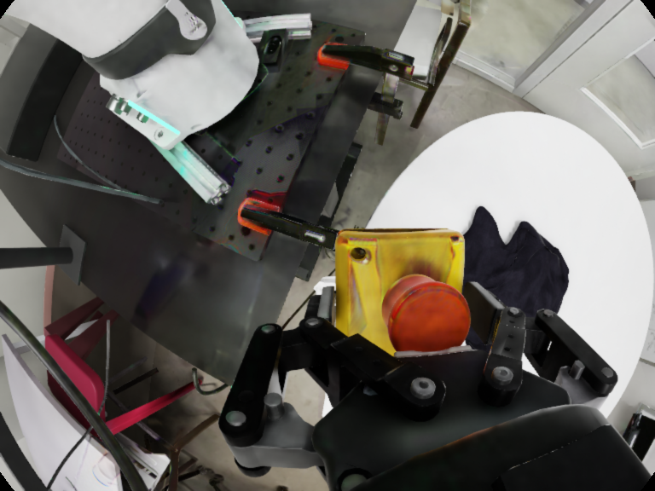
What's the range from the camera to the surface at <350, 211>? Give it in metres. 1.118 m.
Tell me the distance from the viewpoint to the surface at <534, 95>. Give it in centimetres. 98.2 cm.
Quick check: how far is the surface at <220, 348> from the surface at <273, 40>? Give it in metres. 0.365 m.
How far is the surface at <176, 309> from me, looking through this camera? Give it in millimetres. 295 mm.
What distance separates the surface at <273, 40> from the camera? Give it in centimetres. 25.1 cm.
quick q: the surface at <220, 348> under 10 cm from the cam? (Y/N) N.
